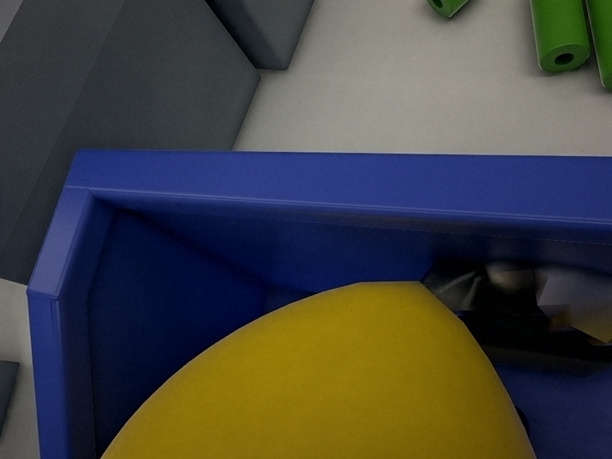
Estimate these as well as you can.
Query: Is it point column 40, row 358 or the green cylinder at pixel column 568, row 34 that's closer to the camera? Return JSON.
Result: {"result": "point column 40, row 358"}
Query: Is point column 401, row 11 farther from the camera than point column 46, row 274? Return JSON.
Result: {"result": true}
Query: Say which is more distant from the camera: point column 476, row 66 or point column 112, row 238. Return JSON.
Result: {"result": "point column 476, row 66"}
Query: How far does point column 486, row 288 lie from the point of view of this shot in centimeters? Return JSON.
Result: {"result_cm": 8.1}
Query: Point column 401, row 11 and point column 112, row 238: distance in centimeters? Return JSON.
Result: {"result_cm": 12.5}
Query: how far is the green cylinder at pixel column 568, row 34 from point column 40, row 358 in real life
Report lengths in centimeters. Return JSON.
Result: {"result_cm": 14.0}
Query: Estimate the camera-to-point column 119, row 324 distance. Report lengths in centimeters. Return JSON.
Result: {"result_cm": 9.5}
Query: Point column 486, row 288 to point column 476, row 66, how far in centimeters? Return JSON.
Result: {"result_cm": 9.4}
